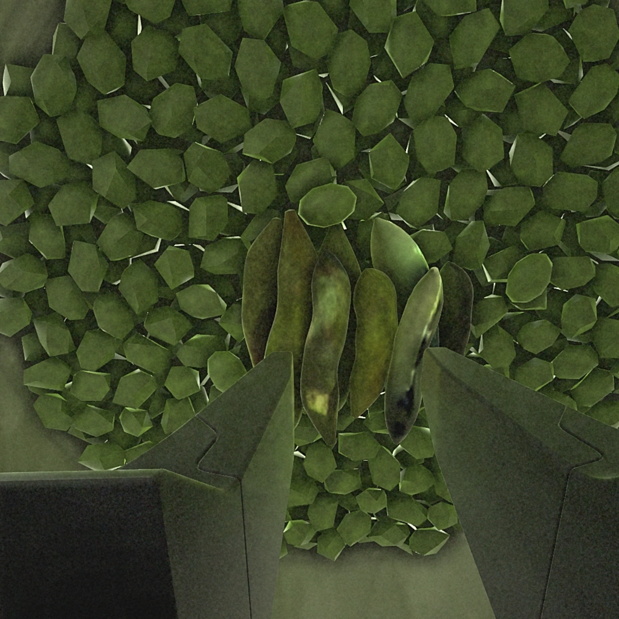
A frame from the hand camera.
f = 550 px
**Compute the distance from the fingertips to the green oval disc @ x=334, y=200.**
3.9 centimeters

**What is the separation between the fingertips and the green pod @ x=324, y=402?**
1.8 centimeters

**The spot at x=71, y=54 closer than 5 centimeters to the fingertips? Write 1 for yes and 0 for no.**
0

